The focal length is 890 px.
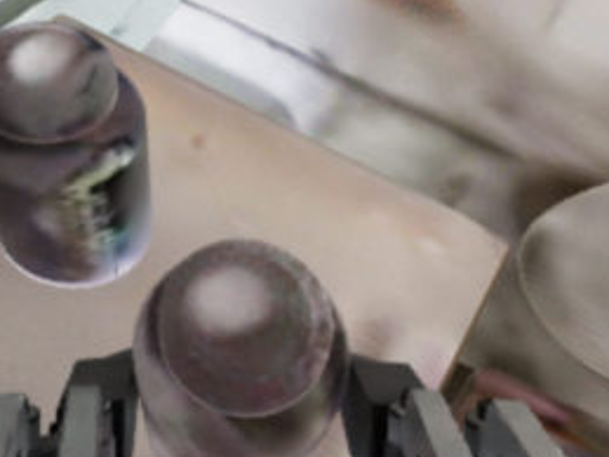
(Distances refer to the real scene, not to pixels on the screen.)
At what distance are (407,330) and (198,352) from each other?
122 mm

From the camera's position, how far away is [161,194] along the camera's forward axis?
0.30 metres

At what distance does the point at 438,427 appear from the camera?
0.467ft

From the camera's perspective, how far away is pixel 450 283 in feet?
0.97

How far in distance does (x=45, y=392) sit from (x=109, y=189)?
0.07m

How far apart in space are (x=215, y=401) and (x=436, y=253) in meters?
0.14

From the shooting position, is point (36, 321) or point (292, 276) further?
point (36, 321)

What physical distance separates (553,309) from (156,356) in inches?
11.39

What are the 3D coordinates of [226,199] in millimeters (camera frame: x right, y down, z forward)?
(-27, -10, 301)

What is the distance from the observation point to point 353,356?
214 mm

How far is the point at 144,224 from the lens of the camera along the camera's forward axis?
0.887 feet

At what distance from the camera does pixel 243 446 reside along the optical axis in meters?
0.19

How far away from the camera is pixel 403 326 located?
0.29m

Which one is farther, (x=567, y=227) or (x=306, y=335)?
(x=567, y=227)

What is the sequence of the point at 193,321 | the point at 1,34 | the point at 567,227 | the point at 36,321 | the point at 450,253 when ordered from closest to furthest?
the point at 193,321 → the point at 1,34 → the point at 36,321 → the point at 450,253 → the point at 567,227

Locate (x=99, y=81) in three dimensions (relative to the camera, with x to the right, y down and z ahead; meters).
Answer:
(-0.050, -0.036, 0.215)

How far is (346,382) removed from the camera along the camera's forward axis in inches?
7.86
